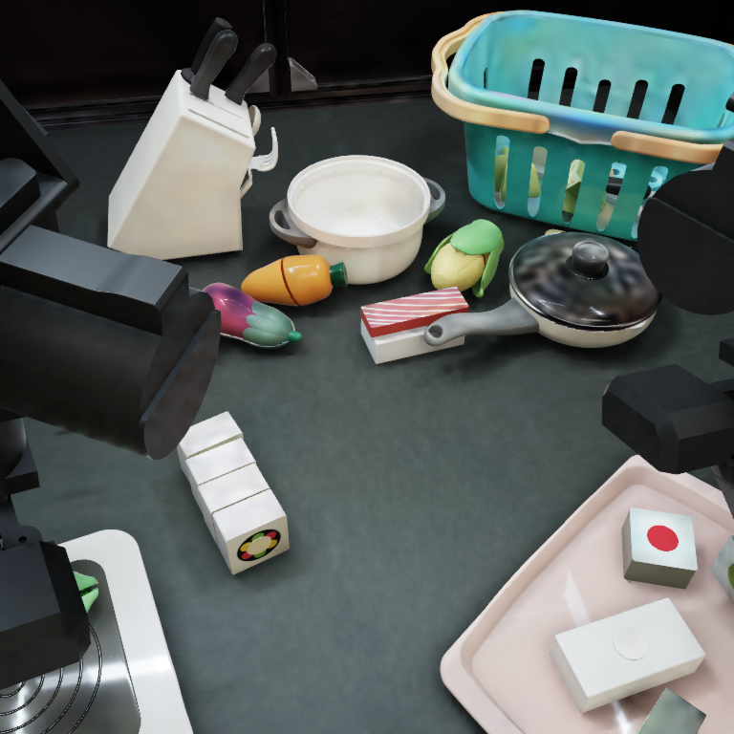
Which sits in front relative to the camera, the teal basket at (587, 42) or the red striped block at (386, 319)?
The red striped block is nearer.
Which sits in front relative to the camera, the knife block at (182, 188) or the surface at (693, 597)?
The surface at (693, 597) is nearer.
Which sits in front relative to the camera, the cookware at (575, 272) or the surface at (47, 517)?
The surface at (47, 517) is nearer.
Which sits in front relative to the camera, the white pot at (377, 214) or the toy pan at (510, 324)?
The toy pan is nearer.
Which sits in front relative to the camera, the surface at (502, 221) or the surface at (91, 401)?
The surface at (91, 401) is nearer.
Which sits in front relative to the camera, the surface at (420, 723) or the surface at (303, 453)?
The surface at (420, 723) is nearer.
